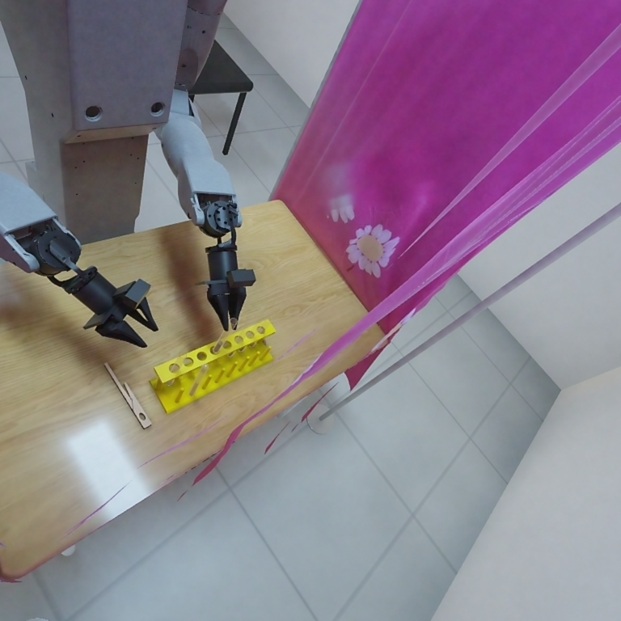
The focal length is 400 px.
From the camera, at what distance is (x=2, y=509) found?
0.67m

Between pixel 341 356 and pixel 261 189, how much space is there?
66.14 inches

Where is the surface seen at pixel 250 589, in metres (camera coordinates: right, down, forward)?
(-0.211, 0.976, 1.387)

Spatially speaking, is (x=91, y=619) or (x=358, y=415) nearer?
(x=91, y=619)

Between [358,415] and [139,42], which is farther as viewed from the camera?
[358,415]

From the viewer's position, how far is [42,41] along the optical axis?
2.099 ft

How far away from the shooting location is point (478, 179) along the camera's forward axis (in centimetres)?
25.8

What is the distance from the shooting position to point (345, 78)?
1.04 metres

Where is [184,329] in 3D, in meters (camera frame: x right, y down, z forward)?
(-0.311, 0.047, 0.978)

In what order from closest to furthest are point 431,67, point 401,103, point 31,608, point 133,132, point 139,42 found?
point 139,42 < point 133,132 < point 431,67 < point 401,103 < point 31,608

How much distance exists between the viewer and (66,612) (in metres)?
1.17

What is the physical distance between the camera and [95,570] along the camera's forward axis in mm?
1243

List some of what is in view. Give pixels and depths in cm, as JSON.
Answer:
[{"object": "wooden test tube holder", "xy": [135, 408], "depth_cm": 82.7}, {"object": "magenta curtain", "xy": [589, 141], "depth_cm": 33.4}]

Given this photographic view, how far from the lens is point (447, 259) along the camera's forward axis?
617mm

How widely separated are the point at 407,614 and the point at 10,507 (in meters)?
1.52

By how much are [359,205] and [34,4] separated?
0.79 m

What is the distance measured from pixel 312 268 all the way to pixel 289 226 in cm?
17.5

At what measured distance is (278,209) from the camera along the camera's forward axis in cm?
135.0
